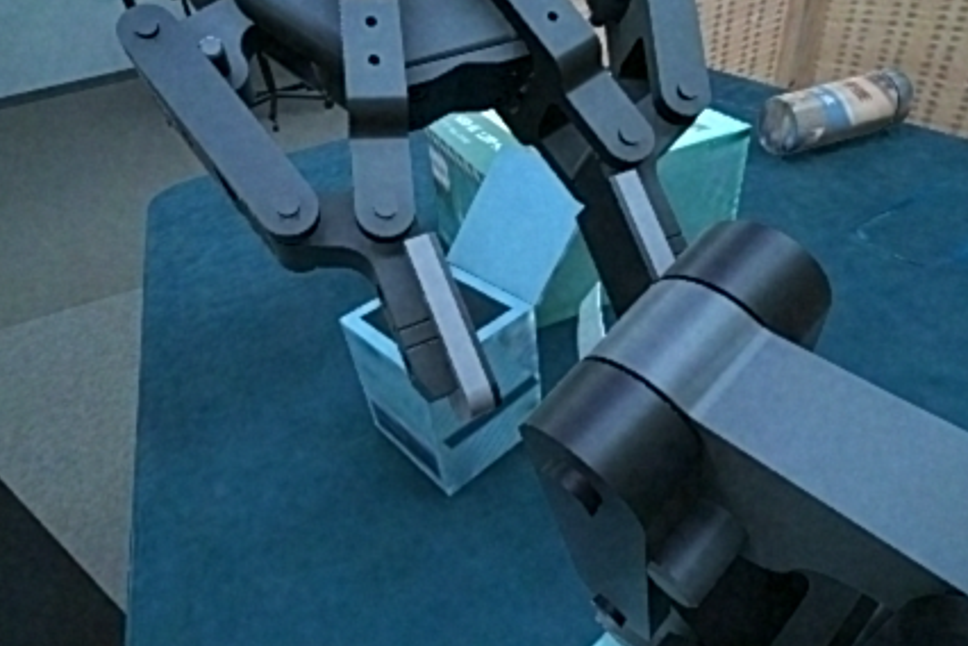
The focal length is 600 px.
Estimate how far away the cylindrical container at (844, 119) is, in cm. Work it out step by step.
Actual size ~ 4.8 cm
Edges: (820, 86), (834, 140)
Apparent size = sqrt((834 - 820)**2 + (140 - 86)**2) = 56 px
Depth = focal length * actual size / apparent size = 600 * 4.8 / 56 = 51.4 cm
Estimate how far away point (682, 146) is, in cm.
36.1
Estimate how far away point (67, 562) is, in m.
0.46
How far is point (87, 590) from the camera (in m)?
0.48
